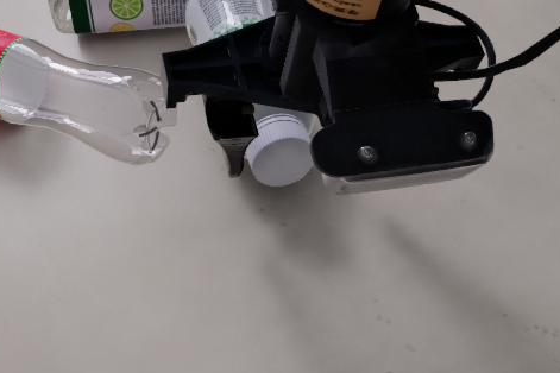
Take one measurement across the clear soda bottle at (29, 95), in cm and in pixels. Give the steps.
Physical size: about 5.4 cm
Edges: (20, 124), (46, 46)
Size in pixels = sqrt((46 - 20)^2 + (124 - 46)^2) = 82 px
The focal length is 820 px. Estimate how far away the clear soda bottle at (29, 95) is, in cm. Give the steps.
Depth = focal length * physical size / size in pixels = 820 * 5.4 / 82 = 54.0 cm
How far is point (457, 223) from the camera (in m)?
0.50
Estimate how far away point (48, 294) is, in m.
0.48
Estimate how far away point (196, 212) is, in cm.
51.7
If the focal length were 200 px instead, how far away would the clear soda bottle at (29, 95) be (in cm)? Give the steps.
Depth = focal length * physical size / size in pixels = 200 * 5.4 / 82 = 13.2 cm
